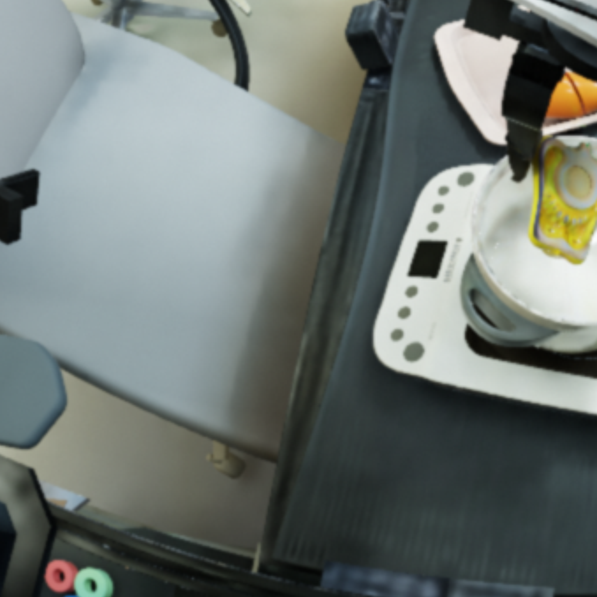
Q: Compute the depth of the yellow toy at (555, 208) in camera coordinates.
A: Approximately 26.0cm.
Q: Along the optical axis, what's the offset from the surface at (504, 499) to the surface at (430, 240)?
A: Approximately 5.1cm.
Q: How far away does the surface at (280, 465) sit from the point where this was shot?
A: Approximately 36.2cm.
